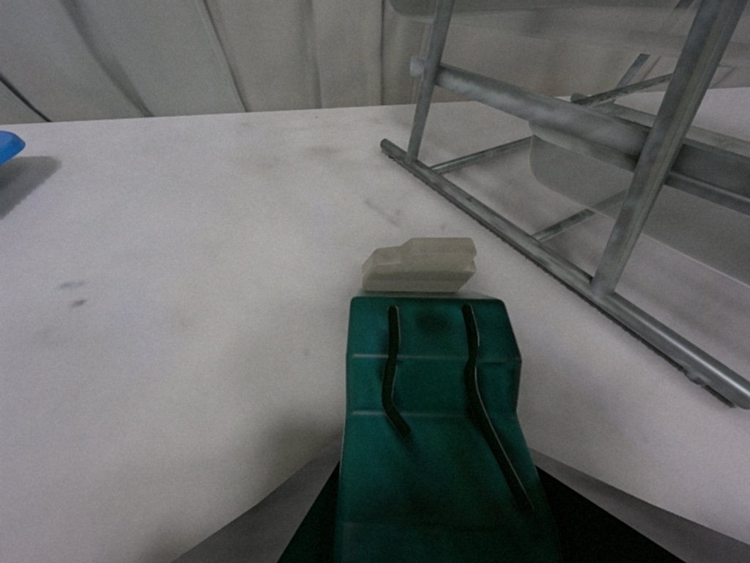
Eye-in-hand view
Q1. fingertips to the silver mesh rack at pixel (x=603, y=148), forward component along the approach axis only? Report lengths in mm. Digits only.
A1. 24

Q2. Is the silver mesh rack at pixel (x=603, y=148) on the gripper's right or left side?
A2. right

